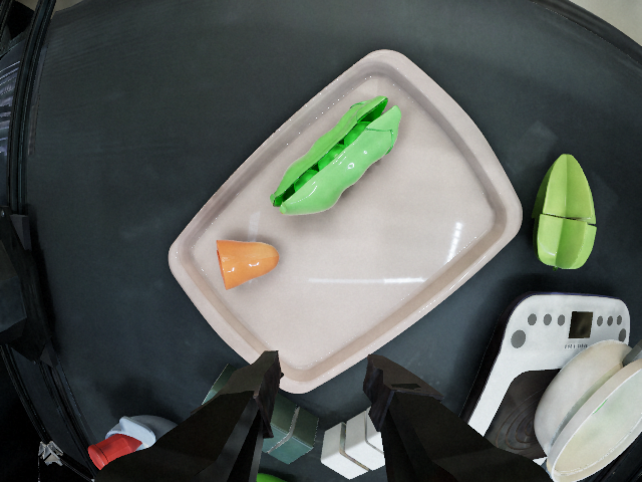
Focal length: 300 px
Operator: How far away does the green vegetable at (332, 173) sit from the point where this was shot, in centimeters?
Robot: about 16.0 cm
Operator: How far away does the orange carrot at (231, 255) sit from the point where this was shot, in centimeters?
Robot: about 17.6 cm
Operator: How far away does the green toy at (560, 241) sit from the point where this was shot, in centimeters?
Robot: about 14.6 cm
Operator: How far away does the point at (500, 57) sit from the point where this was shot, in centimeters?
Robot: about 15.7 cm
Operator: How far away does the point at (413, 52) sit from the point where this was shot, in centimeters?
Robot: about 16.6 cm
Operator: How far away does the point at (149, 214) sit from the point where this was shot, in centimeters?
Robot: about 20.9 cm
